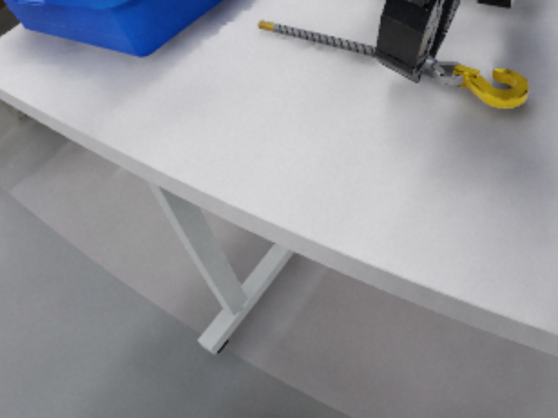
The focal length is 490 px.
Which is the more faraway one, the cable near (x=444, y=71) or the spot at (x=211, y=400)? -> spot at (x=211, y=400)
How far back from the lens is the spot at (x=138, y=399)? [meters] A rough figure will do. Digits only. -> 0.99
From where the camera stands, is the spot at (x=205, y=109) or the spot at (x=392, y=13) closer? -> spot at (x=392, y=13)
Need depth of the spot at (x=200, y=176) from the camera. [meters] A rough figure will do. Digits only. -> 0.30
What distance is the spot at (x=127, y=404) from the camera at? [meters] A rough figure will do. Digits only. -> 0.99
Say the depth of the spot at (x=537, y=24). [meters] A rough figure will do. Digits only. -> 0.33
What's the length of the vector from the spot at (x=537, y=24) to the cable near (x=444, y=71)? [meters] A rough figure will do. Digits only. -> 0.12
